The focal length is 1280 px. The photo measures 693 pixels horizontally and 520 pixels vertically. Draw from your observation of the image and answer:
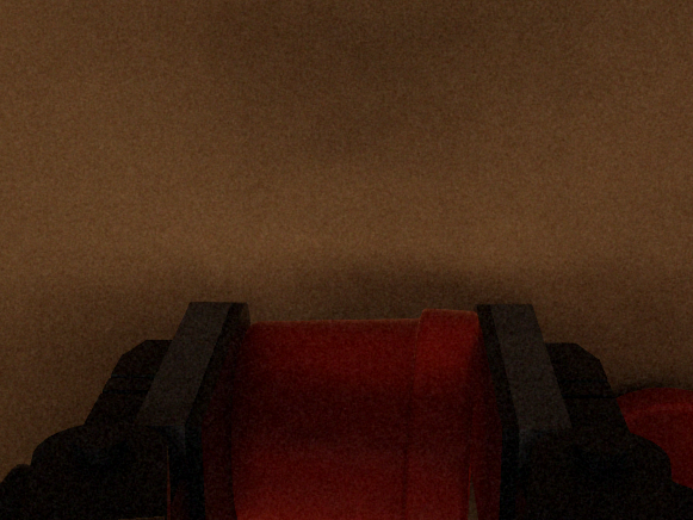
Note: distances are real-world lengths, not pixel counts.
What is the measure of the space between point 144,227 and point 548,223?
0.189 feet

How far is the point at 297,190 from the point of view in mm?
181

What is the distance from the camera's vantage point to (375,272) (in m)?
0.185

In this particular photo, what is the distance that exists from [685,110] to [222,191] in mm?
66

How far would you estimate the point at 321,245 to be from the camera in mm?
184

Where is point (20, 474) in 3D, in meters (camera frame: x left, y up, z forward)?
(0.046, -0.030, 0.179)

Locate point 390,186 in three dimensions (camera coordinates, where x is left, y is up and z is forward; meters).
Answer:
(-0.006, 0.010, 0.181)

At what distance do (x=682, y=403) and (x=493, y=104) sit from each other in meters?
0.051

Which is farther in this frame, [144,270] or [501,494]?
[144,270]

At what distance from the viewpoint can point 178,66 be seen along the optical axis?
176 mm

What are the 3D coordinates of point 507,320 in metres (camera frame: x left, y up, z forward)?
(-0.018, -0.007, 0.147)

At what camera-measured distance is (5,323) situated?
0.612 feet

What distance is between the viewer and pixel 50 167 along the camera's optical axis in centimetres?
18.0

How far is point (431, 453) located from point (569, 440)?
0.078 ft

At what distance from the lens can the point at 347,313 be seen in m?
0.187

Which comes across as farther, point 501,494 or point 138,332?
point 138,332

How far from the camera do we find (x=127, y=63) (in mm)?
176

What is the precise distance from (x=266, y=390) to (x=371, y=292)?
4.6 cm

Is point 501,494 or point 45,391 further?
point 45,391

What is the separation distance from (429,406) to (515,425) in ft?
0.058

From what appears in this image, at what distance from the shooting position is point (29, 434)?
0.629ft
